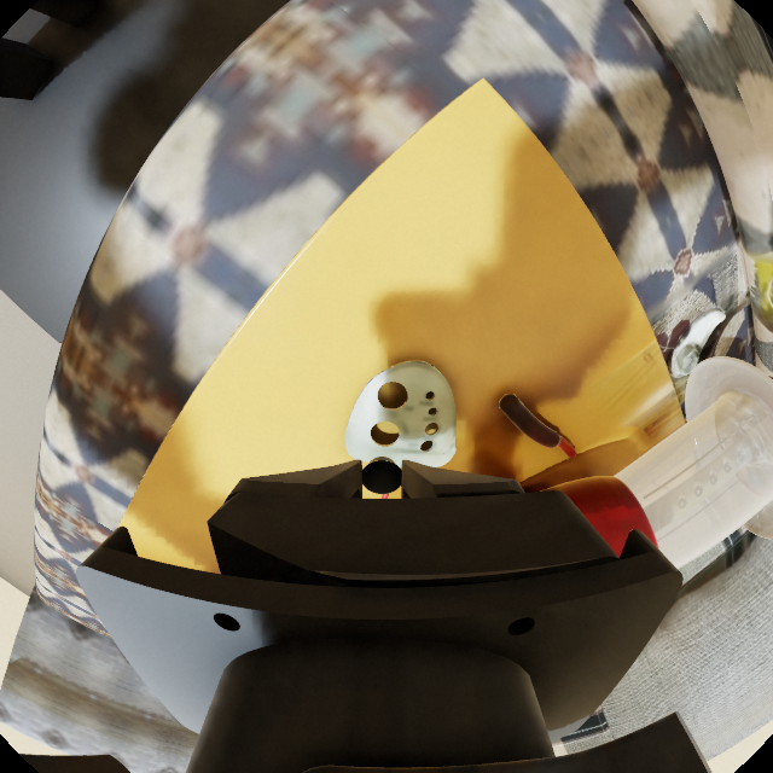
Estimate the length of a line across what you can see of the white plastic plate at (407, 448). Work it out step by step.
Real size ≈ 5.5 cm
Edges: (350, 413), (455, 413)
Apparent size = 455 - 350 = 105 px
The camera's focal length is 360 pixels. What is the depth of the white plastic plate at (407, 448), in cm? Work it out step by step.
Depth = focal length * real size / apparent size = 360 * 5.5 / 105 = 18.9 cm
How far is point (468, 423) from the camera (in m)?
0.199
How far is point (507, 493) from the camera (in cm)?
6.5
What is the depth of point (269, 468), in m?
0.198
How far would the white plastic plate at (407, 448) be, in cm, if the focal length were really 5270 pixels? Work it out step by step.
Depth = focal length * real size / apparent size = 5270 * 5.5 / 105 = 276.0 cm
